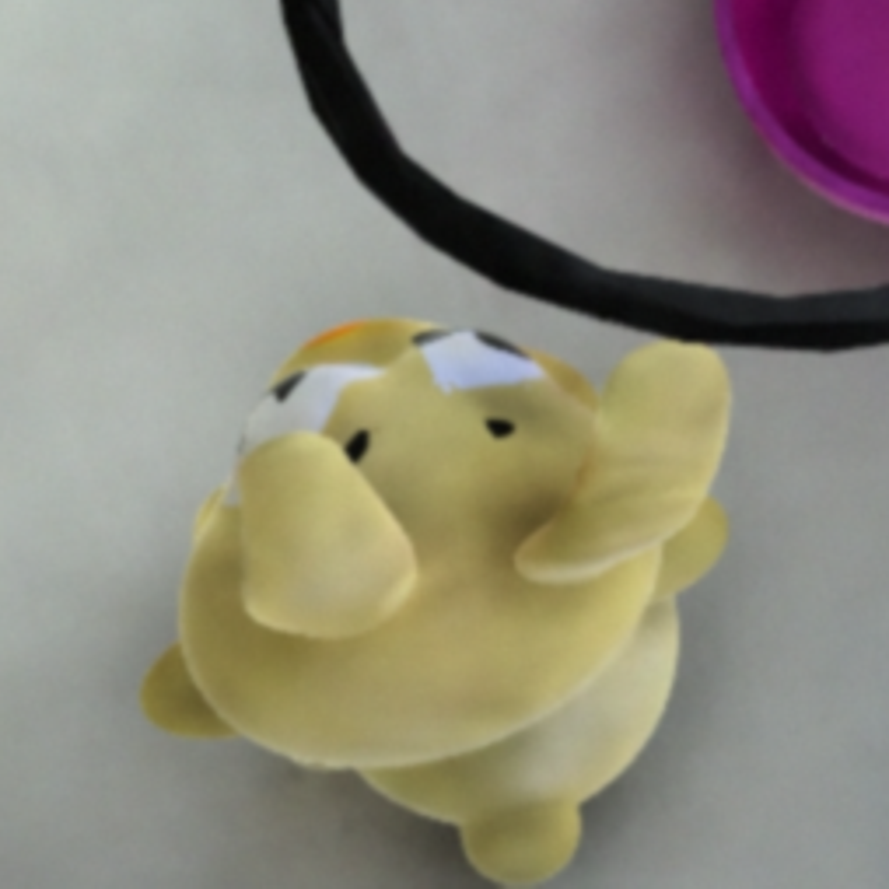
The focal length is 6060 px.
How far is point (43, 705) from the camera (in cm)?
79.9
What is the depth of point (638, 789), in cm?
79.2
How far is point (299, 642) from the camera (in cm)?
70.7
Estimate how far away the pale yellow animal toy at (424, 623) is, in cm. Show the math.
True span ≈ 5.6 cm
Endpoints: (357, 772), (548, 353)
Span in the image = sqrt((548 - 357)^2 + (772 - 353)^2) = 460 px
Distance = focal length * true span / span in the image = 6060 * 5.6 / 460 = 73.8 cm
